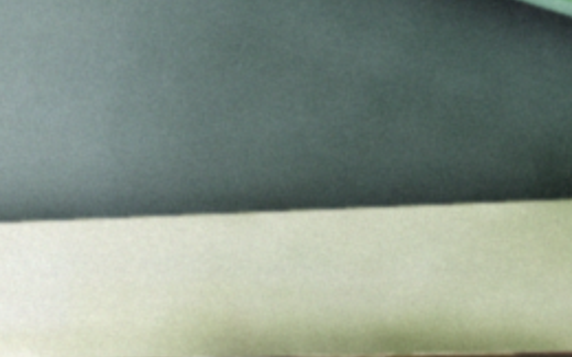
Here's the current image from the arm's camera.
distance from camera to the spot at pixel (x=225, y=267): 103 mm
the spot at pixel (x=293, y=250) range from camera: 102 mm
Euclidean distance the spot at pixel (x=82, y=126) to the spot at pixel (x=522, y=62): 31 mm
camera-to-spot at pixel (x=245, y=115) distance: 110 mm
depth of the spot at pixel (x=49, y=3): 115 mm
